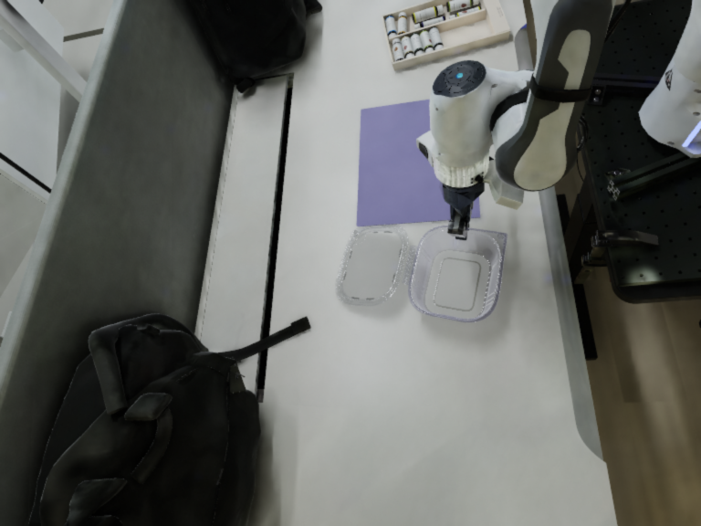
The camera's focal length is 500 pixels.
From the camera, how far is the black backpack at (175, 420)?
685 mm

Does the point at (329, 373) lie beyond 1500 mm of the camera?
no

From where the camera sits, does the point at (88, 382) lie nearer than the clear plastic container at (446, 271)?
yes

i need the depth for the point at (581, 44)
522 mm

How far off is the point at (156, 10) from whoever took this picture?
1038 mm

